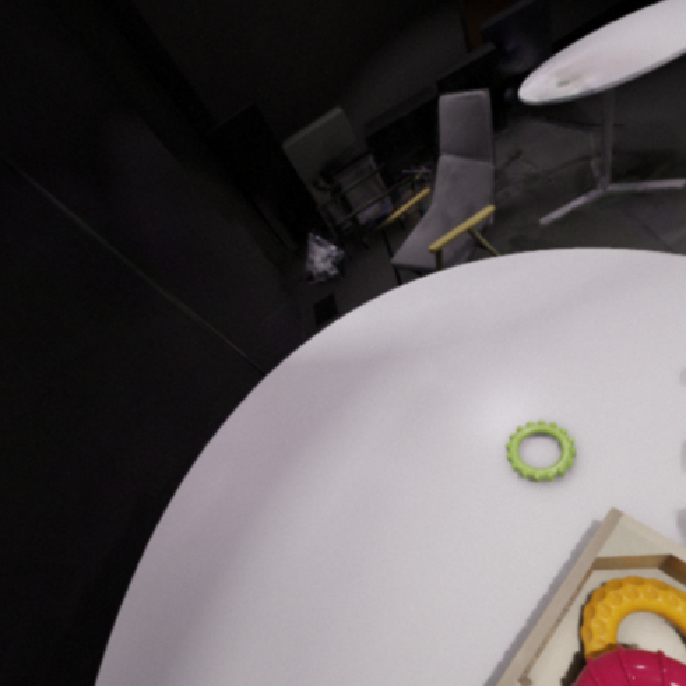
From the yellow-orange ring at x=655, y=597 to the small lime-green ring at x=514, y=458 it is 14.7 cm.
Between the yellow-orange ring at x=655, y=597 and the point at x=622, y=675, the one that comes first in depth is the point at x=622, y=675.
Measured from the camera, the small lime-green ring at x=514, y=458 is 27.6 cm away.
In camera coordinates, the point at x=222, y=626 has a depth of 34.1 cm.
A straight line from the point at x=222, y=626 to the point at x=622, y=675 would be 39.1 cm long.
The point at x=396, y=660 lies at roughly 22.2 cm from the camera.
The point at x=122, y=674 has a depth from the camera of 37.1 cm.
